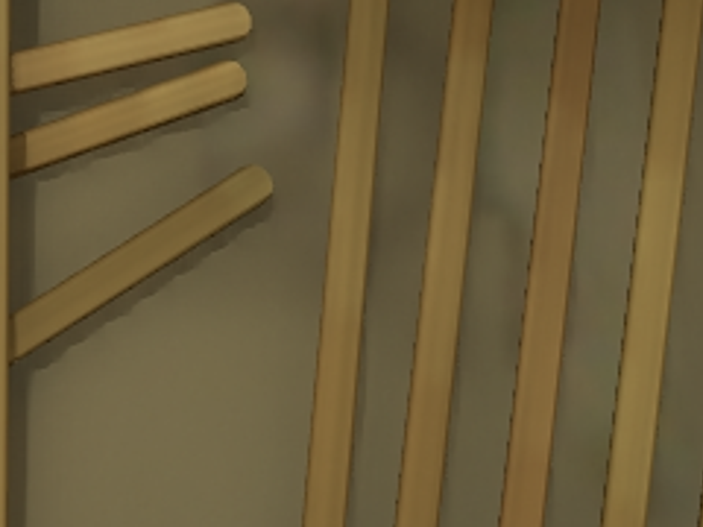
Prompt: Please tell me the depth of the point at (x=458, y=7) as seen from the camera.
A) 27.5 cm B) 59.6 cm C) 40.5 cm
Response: A

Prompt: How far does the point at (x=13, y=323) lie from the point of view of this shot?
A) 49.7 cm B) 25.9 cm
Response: B

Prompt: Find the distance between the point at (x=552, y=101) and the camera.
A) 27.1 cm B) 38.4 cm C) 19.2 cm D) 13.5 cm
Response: A

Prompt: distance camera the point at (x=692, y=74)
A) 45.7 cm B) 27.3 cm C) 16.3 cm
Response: B

